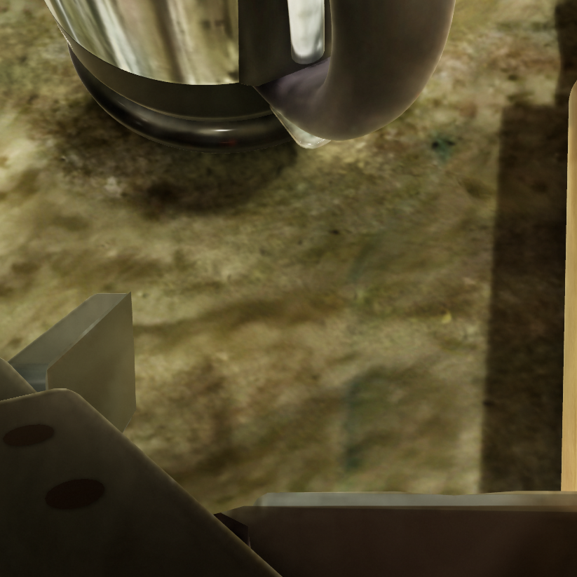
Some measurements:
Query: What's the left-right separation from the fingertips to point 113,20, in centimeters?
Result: 7.8 to the left
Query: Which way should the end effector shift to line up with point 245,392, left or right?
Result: left
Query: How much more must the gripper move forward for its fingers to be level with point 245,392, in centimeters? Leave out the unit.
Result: 13.0
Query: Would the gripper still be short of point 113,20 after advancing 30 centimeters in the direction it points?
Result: no
